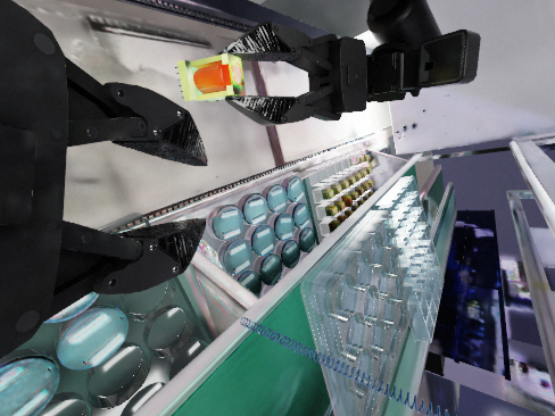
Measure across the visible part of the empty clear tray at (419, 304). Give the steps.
Actual size ≈ 37.0 cm
Opposite edges: (392, 185), (433, 331)
Size in pixels = √((433 − 392)² + (331 − 185)²) = 152 px
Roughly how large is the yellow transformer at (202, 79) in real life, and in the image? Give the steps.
Actual size ≈ 5.5 cm
Opposite edges: (180, 83), (243, 74)
Size in pixels = √((243 − 180)² + (83 − 74)²) = 64 px
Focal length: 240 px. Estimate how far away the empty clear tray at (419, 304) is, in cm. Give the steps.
Depth = focal length × actual size ÷ size in pixels = 240 × 37.0 ÷ 152 = 58.4 cm
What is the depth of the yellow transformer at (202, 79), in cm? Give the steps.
Depth = focal length × actual size ÷ size in pixels = 240 × 5.5 ÷ 64 = 20.6 cm
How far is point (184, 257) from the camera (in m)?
0.146
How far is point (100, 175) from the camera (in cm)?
39.0
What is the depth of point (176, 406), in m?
0.191
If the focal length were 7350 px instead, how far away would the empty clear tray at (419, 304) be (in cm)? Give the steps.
Depth = focal length × actual size ÷ size in pixels = 7350 × 37.0 ÷ 152 = 1789.1 cm
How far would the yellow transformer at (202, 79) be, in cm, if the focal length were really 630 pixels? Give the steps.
Depth = focal length × actual size ÷ size in pixels = 630 × 5.5 ÷ 64 = 54.1 cm
